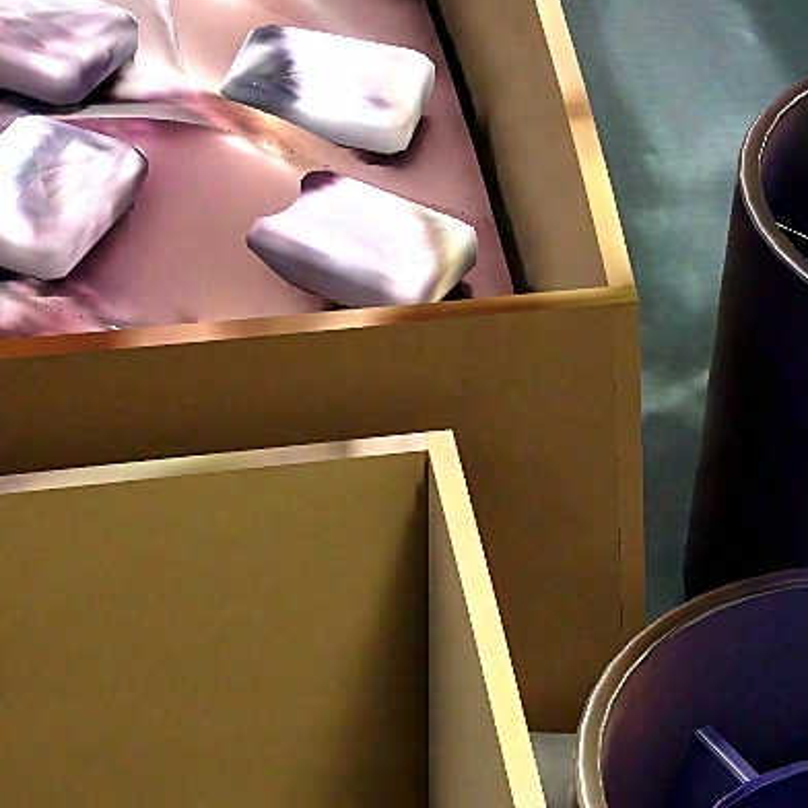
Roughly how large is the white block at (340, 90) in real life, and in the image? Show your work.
Actual size ≈ 2.3 cm
Endpoints: (230, 69), (424, 107)
Apparent size = √((424 − 230)² + (107 − 69)²) = 198 px
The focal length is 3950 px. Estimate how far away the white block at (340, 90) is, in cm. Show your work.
Depth = focal length × actual size / apparent size = 3950 × 2.3 / 198 = 45.9 cm
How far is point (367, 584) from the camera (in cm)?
36.6
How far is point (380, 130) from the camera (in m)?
0.453
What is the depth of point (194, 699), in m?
0.371
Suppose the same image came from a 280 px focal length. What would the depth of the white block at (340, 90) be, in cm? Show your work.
Depth = focal length × actual size / apparent size = 280 × 2.3 / 198 = 3.3 cm
